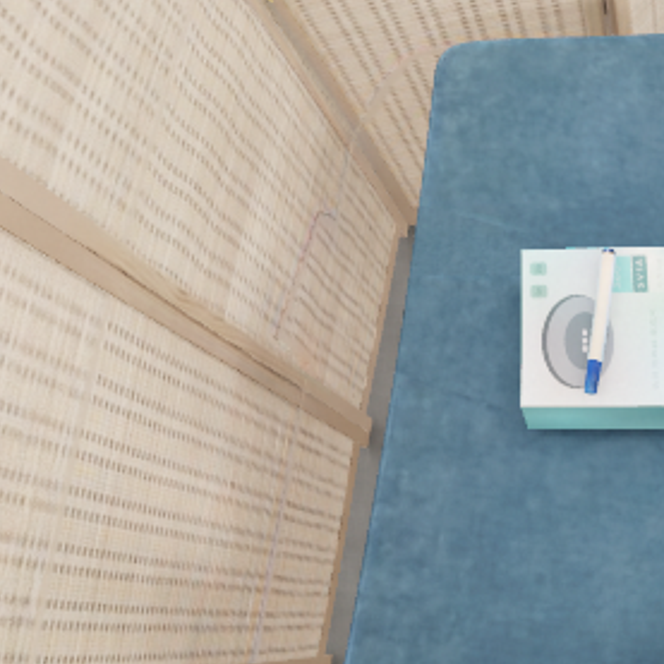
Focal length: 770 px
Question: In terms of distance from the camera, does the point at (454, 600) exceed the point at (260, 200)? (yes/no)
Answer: no

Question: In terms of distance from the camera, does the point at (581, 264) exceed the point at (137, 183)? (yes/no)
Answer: no

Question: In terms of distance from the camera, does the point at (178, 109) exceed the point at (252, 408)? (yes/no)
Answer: no

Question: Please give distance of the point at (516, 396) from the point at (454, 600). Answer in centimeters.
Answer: Roughly 22.9 centimetres.

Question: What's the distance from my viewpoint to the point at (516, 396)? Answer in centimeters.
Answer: Somewhere near 82.9 centimetres.

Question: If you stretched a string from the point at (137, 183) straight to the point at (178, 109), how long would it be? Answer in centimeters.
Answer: It comes to 13.0 centimetres.

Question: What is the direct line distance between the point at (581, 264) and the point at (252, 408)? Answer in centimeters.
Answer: ~59.1 centimetres

